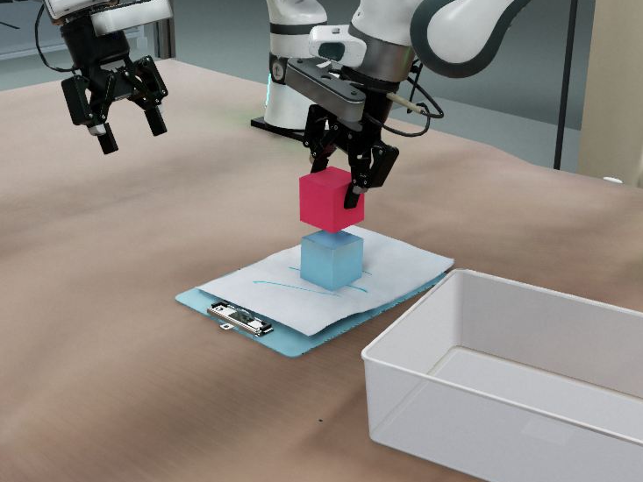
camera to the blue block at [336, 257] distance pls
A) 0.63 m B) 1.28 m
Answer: B
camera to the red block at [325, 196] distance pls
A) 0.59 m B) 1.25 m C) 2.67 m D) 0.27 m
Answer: B
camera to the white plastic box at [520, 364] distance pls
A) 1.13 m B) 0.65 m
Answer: A
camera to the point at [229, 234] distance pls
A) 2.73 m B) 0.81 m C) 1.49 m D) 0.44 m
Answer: C
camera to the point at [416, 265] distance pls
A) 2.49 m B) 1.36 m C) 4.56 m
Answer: B
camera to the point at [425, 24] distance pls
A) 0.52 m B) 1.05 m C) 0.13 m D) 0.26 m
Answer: B
